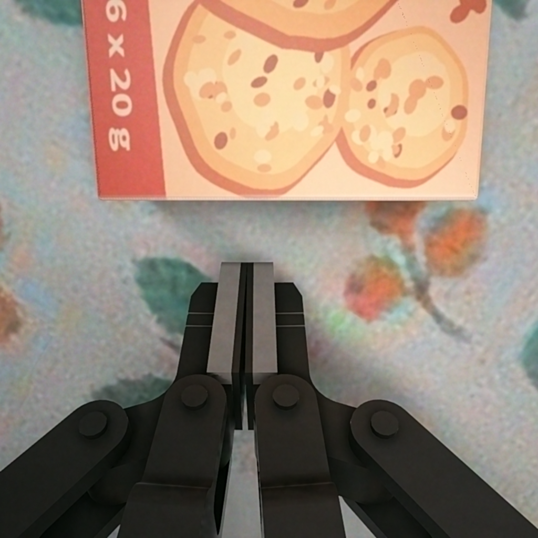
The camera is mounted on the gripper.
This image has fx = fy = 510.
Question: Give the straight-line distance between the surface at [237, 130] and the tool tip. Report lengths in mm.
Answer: 45 millimetres

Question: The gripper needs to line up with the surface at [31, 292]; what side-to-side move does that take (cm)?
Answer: Left: 8 centimetres

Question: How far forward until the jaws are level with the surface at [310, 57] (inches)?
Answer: 1 inch

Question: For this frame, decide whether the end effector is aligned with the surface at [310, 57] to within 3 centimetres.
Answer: No

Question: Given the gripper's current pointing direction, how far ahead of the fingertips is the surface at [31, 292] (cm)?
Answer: 3 centimetres

